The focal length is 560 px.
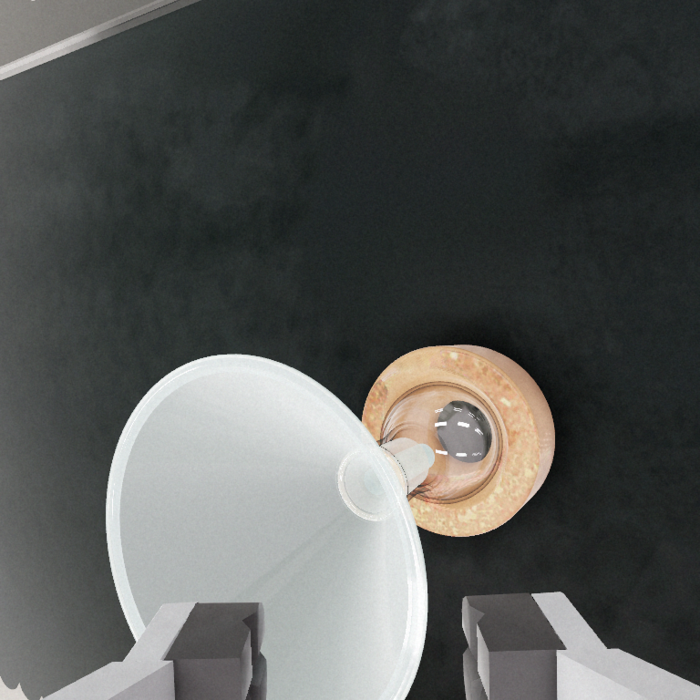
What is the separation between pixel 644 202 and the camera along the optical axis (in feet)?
0.705

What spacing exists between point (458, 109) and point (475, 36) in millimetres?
32

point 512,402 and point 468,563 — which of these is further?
point 468,563

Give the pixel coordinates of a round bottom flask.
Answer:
(452,450)

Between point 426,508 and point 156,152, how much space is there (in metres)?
0.283

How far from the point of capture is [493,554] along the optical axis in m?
0.251

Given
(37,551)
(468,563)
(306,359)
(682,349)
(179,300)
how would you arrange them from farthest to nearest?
(37,551) > (179,300) > (306,359) > (468,563) > (682,349)

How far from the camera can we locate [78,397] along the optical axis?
1.371ft

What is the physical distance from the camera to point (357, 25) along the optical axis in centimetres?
28.0

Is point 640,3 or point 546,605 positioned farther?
point 640,3

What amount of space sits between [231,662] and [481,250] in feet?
0.699

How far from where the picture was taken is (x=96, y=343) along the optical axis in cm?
40.4

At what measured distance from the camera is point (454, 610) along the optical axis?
0.860 feet

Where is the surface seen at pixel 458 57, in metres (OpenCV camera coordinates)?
(0.050, -0.133, 0.253)

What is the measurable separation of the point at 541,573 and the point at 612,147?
179 mm

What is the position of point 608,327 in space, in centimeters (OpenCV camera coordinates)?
(10.4, -0.9, 22.3)

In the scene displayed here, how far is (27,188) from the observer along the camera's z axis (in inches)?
17.58

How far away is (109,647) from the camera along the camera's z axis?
1.334 ft
